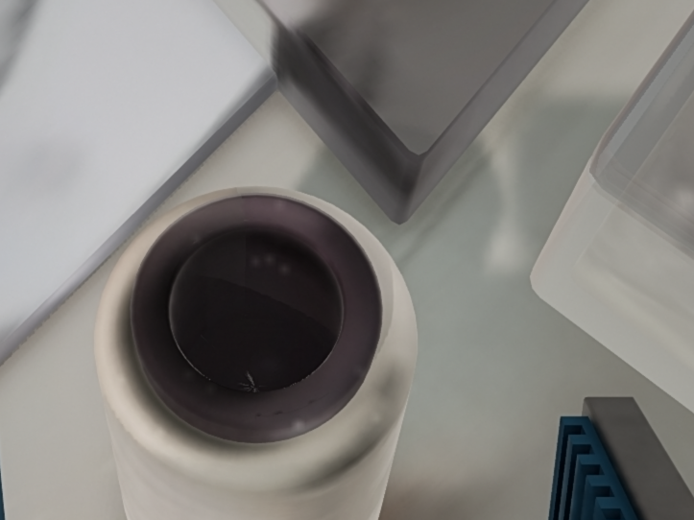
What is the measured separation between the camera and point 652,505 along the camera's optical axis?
128mm

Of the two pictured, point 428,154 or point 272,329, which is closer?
point 272,329

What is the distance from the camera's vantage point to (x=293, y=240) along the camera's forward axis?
0.529ft

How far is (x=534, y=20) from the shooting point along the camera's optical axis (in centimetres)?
26.9

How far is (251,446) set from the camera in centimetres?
15.6

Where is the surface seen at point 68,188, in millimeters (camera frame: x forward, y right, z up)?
(276, -63, 16)

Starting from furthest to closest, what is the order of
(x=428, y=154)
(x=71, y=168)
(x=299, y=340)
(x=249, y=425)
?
(x=71, y=168)
(x=428, y=154)
(x=299, y=340)
(x=249, y=425)

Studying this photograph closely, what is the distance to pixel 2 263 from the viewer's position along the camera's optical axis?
0.268 m

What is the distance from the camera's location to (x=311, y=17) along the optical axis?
266 mm

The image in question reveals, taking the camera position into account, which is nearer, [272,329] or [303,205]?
[303,205]

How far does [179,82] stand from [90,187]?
34mm

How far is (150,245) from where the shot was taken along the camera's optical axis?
6.52 inches

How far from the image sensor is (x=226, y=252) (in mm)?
166

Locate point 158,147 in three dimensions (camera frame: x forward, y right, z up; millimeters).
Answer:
(281, -43, 26)

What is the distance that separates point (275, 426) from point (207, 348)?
45 mm

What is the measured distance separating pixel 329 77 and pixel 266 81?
0.098 ft

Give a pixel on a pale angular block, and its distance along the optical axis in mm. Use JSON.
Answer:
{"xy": [114, 35], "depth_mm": 291}

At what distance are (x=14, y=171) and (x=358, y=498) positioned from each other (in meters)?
0.132

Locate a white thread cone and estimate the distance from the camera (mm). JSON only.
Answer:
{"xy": [249, 306], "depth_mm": 192}
